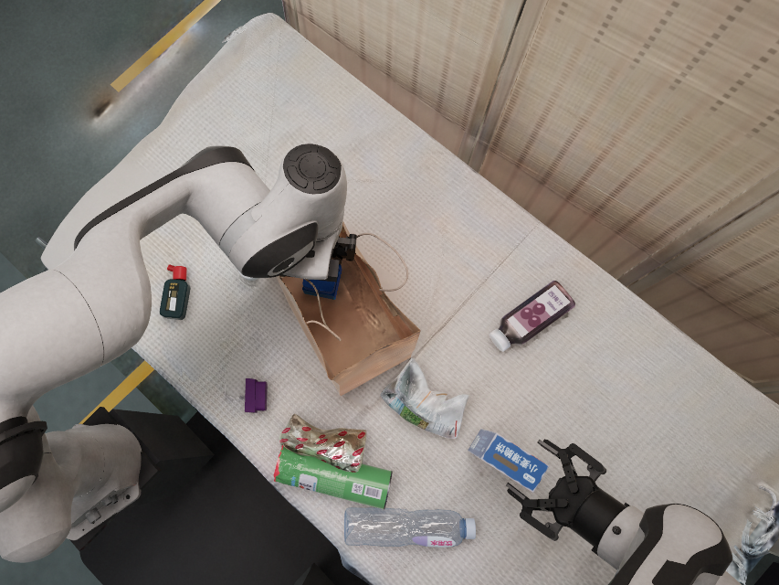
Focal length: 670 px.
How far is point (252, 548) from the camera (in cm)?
177.0
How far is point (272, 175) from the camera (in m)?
1.377
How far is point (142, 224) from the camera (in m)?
0.749
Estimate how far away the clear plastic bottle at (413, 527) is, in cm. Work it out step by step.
True size ≈ 21.1 cm
Opposite edges: (344, 526), (466, 529)
Size in pixels = √((466 - 344)² + (529 - 526)²) = 122 px
Depth = focal length · true size / size in pixels = 670 · 21.1 / 122 = 115.9 cm
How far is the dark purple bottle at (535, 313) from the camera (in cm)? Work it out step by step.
True size ≈ 14.1 cm
Opposite edges: (505, 336), (566, 291)
Size in pixels = √((566 - 505)² + (336 - 291)²) = 76 px
Depth = focal length · true size / size in pixels = 670 · 14.1 / 76 = 124.3 cm
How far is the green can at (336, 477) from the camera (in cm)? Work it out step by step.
True size ≈ 20.3 cm
Opposite edges: (276, 462), (388, 490)
Size in pixels = √((388 - 276)² + (490 - 462)²) = 115 px
Depth = focal length · true size / size in pixels = 670 · 20.3 / 115 = 118.3 cm
